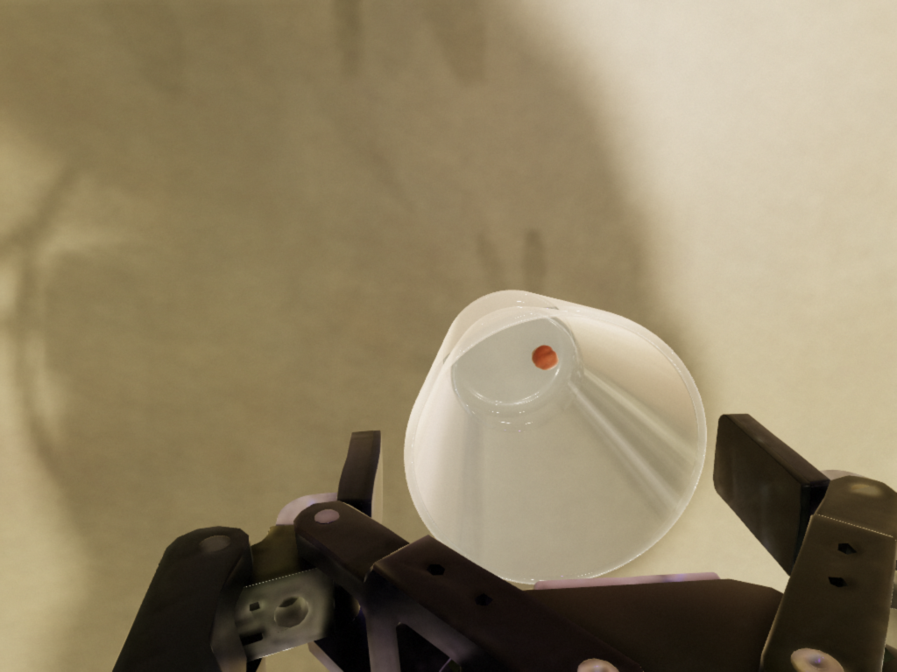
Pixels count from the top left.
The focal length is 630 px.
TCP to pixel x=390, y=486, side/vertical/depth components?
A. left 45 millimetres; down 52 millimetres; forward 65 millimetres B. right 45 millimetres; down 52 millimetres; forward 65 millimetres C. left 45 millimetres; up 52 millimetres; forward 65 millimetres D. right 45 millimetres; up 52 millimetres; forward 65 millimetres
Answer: A.
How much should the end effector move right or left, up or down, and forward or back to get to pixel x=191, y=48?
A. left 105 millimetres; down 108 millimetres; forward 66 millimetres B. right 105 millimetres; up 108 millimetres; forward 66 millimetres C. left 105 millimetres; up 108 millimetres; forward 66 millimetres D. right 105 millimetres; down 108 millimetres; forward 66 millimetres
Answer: C.
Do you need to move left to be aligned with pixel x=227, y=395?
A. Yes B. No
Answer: A.
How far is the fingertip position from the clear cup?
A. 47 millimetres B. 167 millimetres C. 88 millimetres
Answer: A.
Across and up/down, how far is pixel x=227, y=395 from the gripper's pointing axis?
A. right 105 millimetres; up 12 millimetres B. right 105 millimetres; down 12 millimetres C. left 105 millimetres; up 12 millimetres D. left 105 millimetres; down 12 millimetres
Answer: D.
